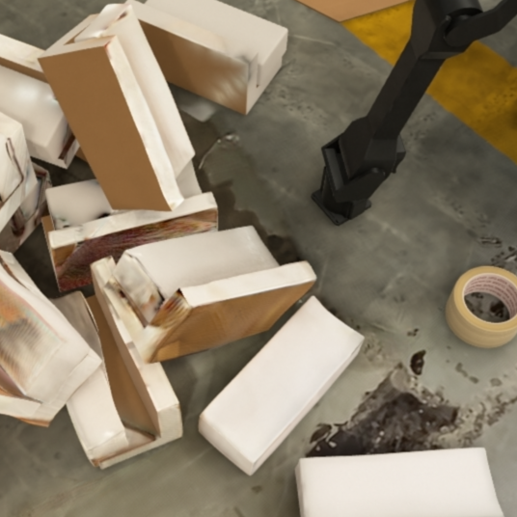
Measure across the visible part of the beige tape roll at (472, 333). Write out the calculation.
Actual size: about 10.9 cm
Edge pixels: (469, 344), (506, 270)
Size in pixels = sqrt((506 - 469)^2 + (344 - 270)^2) = 83 px
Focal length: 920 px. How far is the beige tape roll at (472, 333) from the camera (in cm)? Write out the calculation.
Distance from the camera = focal length * actual size / size in pixels = 920 * 10.9 / 83 = 120.8 cm
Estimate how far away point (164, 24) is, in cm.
138.4
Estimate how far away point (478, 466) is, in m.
1.103
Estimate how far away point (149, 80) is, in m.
1.194
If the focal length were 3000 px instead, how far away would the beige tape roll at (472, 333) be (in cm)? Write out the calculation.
Distance from the camera = focal length * actual size / size in pixels = 3000 * 10.9 / 83 = 394.0 cm
